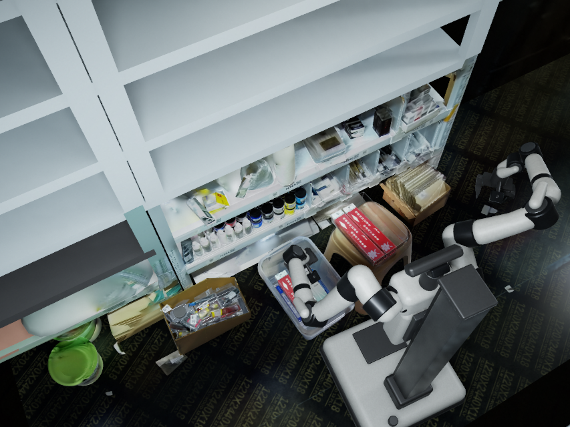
(1) distance camera the green tub at column 86, row 361
Give it in centimeters.
Solution: 252 cm
(2) How far does the cardboard box at column 189, row 339 lie from the point of view of this shot, in centimeters?
Solution: 254 cm
(3) does the surface at column 444, row 78 sit closer to the lens than the surface at column 393, row 131 does
Solution: no
(4) Camera distance of the surface at column 546, row 406, in centimeters?
Solution: 249 cm
(5) Tell me: the surface at column 57, row 299 or the surface at column 164, row 9, which is nearer the camera?
Solution: the surface at column 164, row 9
(6) Which has more distance from the camera: the surface at column 353, row 169 or the surface at column 333, row 123?
Solution: the surface at column 353, row 169
